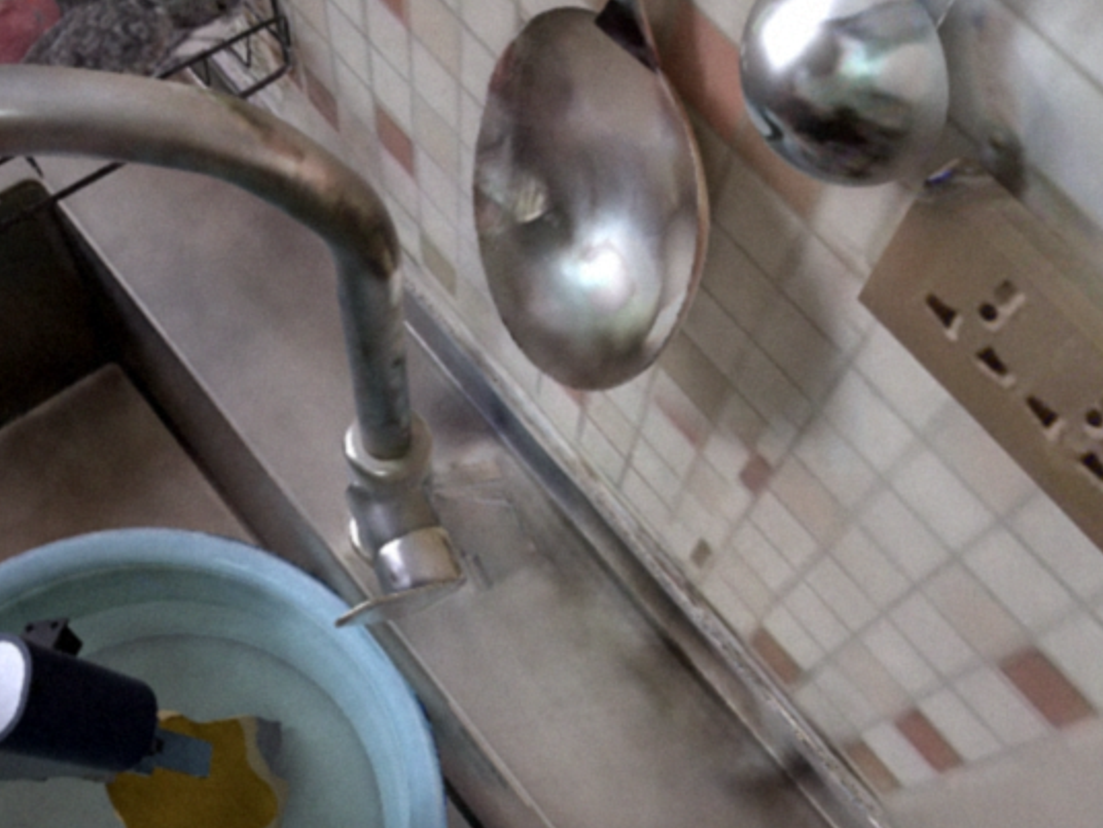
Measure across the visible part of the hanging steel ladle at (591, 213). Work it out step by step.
Real span ≈ 12.1 cm
Edge pixels: (543, 12), (631, 378)
Span in pixels = √((631 − 543)² + (378 − 12)²) = 376 px
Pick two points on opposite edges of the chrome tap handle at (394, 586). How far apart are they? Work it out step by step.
Real span ≈ 3.3 cm
Edge pixels: (379, 550), (407, 615)
Span in pixels = √((407 − 379)² + (615 − 550)²) = 71 px
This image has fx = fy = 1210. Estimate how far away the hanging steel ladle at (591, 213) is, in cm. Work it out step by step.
Distance from the camera = focal length × real span ÷ span in pixels = 1210 × 12.1 ÷ 376 = 38.9 cm
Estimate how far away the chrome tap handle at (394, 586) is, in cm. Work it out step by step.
Distance from the camera = focal length × real span ÷ span in pixels = 1210 × 3.3 ÷ 71 = 56.2 cm
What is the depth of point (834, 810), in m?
0.622
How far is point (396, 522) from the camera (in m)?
0.565
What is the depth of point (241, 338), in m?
0.709
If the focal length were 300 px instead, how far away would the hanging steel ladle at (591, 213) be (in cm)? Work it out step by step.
Distance from the camera = focal length × real span ÷ span in pixels = 300 × 12.1 ÷ 376 = 9.7 cm
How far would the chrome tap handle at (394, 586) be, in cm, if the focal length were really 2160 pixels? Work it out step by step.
Distance from the camera = focal length × real span ÷ span in pixels = 2160 × 3.3 ÷ 71 = 100.4 cm
